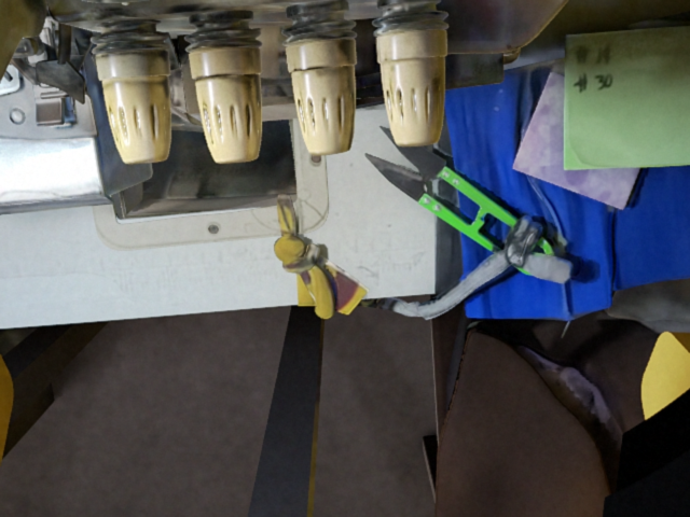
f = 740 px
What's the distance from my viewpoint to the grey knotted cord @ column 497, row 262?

The depth is 40.4 centimetres.

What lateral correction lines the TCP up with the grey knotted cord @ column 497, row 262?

Something like 8.6 centimetres to the right.

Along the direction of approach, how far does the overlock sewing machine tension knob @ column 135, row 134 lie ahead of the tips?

Around 12.0 centimetres to go.

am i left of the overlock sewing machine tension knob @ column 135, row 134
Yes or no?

no

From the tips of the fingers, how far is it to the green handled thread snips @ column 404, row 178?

30.7 centimetres from the fingertips.

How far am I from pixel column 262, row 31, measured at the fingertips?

20.8 centimetres in a straight line.

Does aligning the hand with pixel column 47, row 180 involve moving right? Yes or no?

no

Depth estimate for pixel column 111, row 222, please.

41.7 centimetres or so.

